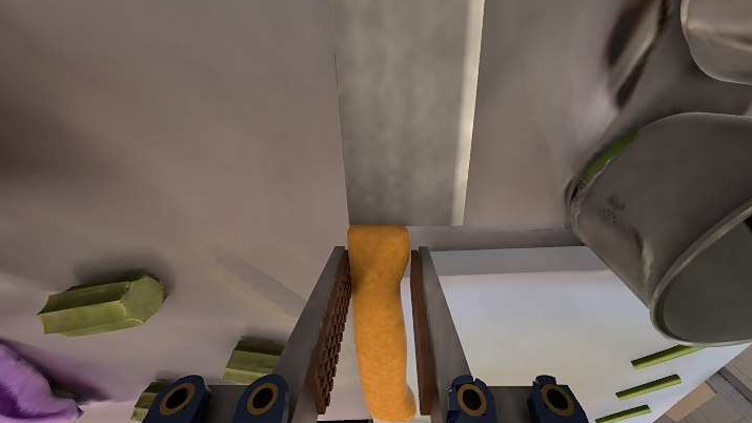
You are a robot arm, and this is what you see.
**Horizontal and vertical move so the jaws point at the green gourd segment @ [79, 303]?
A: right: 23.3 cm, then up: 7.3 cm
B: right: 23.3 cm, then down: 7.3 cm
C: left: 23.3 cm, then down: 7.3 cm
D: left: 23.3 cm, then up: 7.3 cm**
C

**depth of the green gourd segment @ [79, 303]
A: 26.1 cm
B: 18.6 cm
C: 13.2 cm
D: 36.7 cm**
B

